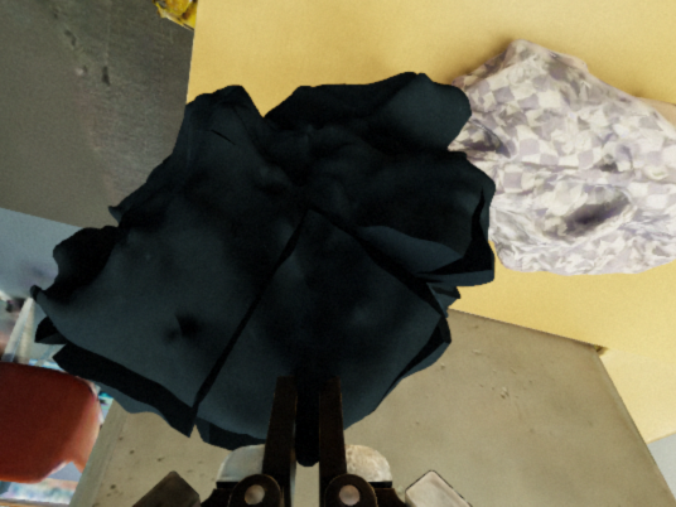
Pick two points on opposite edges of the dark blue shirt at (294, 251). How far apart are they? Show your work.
Actual span ≈ 25.8 cm
Endpoints: (145, 412), (449, 84)
Span in pixels = √((449 - 145)² + (412 - 84)²) = 447 px
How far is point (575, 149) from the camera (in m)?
0.328
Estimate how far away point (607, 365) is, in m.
0.761
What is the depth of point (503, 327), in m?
0.665
